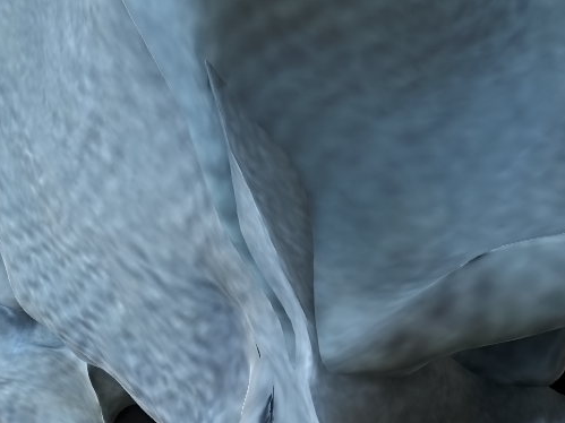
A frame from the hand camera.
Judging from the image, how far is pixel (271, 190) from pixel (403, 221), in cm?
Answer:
Around 2.1 centimeters, point to point.
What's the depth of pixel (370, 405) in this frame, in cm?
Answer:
About 12.2 centimeters.
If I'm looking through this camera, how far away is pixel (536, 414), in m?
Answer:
That's 0.164 meters.
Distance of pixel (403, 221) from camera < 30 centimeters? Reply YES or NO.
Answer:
YES
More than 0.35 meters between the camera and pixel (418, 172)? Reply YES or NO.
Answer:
NO
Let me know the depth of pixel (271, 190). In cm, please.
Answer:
12.4 centimeters from the camera.
